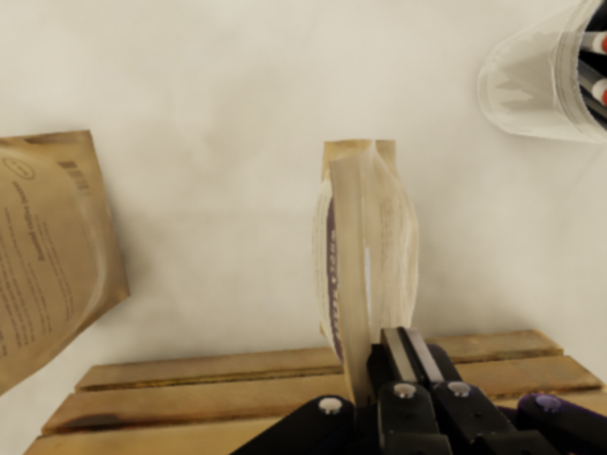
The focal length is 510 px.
### how far forward must the claw go to be level with the clear glass seen at [520, 82]
In centimeters, please. Use a full sentence.
Only counting the approach direction, the clear glass seen at [520, 82] is forward of the fingertip plane by 14.6cm.

### Horizontal alignment with the clear glass seen at [520, 82] requires moving which way, left or right? Use a full sentence.
From the hand's current position, the clear glass seen at [520, 82] is to the right.

